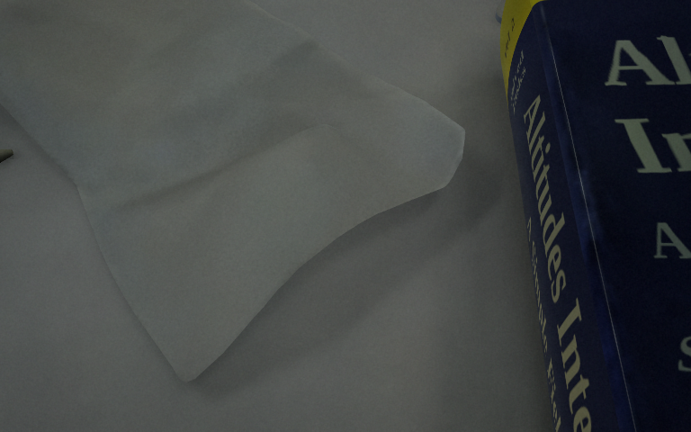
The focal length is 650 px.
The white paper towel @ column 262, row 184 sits 17cm from the camera.
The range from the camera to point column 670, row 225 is 12cm.
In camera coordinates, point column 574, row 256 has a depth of 13cm.
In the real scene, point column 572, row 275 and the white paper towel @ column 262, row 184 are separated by 8cm, point to point.
